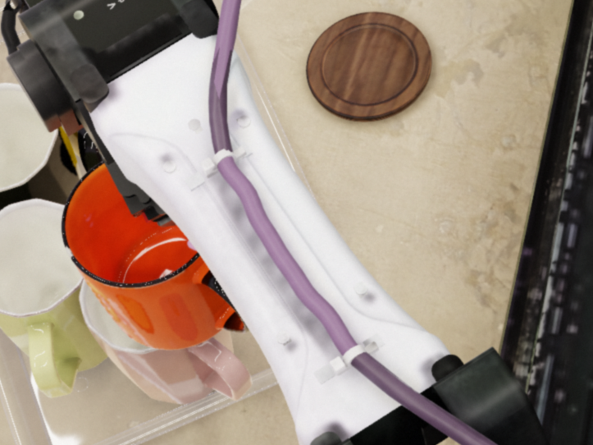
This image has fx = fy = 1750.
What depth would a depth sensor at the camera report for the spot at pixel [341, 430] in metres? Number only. 0.621
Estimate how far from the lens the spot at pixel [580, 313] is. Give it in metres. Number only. 1.138
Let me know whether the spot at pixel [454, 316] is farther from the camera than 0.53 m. yes
